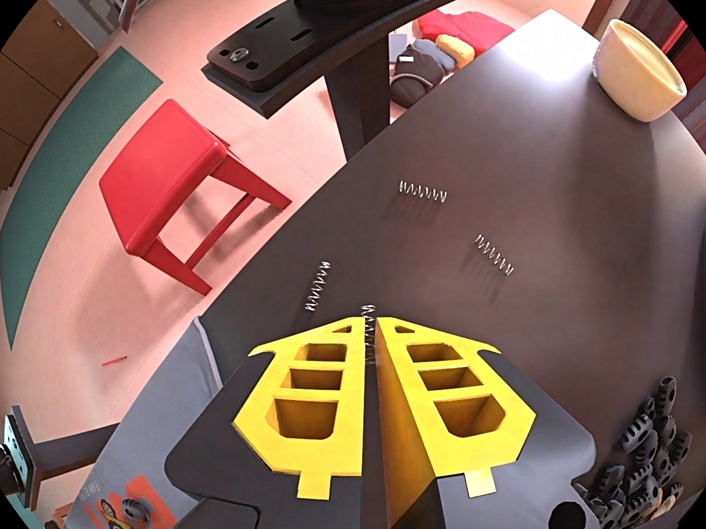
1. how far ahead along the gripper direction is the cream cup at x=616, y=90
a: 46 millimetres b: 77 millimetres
b
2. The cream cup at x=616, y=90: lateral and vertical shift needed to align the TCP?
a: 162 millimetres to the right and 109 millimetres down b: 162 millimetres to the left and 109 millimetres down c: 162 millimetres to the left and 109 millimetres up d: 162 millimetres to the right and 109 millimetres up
d
